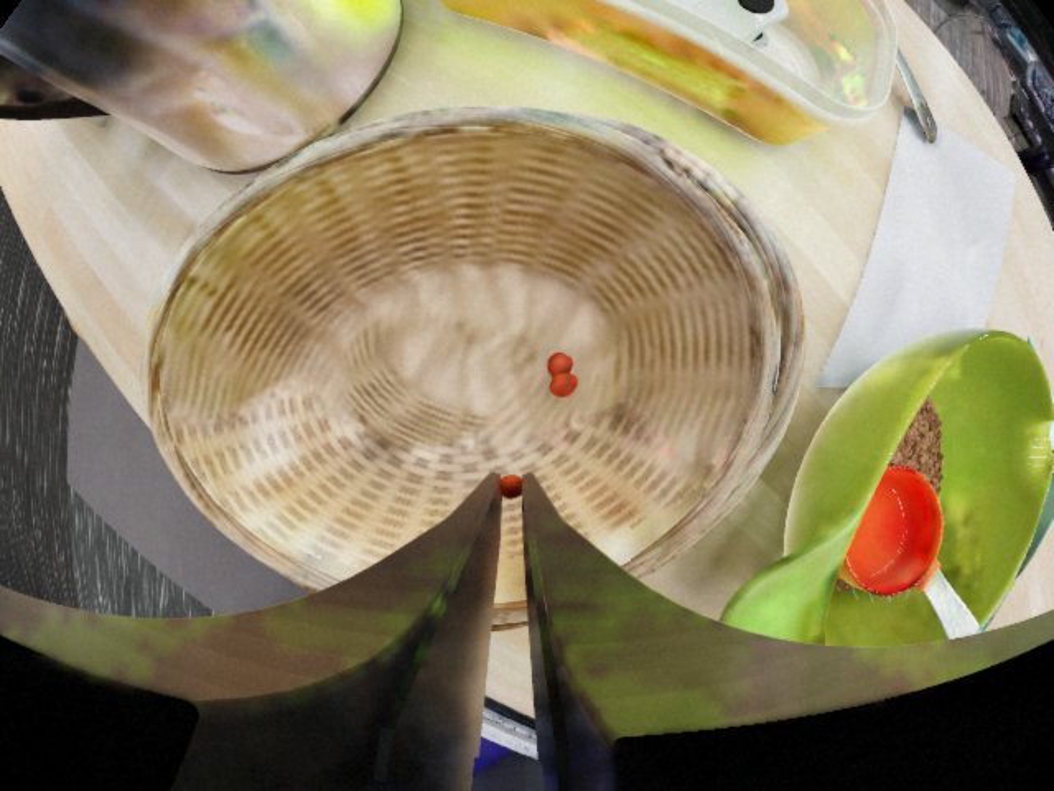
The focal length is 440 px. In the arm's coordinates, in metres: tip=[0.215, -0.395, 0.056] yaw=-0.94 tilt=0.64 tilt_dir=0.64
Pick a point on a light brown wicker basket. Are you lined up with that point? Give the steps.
Light brown wicker basket: pixel (432, 262)
Where the gripper would land if lowered vertically: (515, 436)
Error right in the image ≈ -0.030 m
Error up in the image ≈ 0.064 m
Image right, in the arm's axes = (cos(yaw), sin(yaw)) = (cos(-0.94), sin(-0.94)) = (0.590, -0.808)
Image up, in the arm's axes = (-sin(yaw), cos(yaw)) = (0.808, 0.590)
Move = error right · image right + error up · image up = -0.030 · (0.590, -0.808) + 0.064 · (0.808, 0.590) = (0.034, 0.062) m
Goal = tip + move = (0.215, -0.395) + (0.034, 0.062) = (0.249, -0.333) m
Distance to move = √(0.034² + 0.062²) = 0.071 m
Lined up (within 0.02 m)? 0.071 ≥ 0.02, so no
